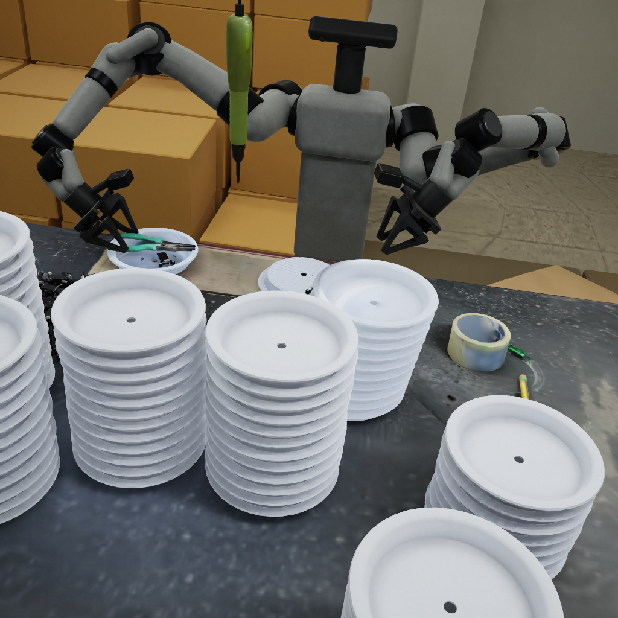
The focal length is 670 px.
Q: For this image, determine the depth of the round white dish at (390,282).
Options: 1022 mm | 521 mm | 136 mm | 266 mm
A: 1022 mm
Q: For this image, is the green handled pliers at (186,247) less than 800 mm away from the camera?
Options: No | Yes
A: No
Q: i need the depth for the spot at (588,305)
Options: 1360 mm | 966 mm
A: 1360 mm
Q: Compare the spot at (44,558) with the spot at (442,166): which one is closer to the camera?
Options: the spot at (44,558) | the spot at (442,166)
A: the spot at (44,558)
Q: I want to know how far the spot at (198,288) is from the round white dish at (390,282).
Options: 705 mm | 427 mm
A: 427 mm
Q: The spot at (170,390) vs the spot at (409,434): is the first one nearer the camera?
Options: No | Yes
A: Yes
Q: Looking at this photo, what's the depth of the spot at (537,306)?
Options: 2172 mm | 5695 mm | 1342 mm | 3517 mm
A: 1342 mm
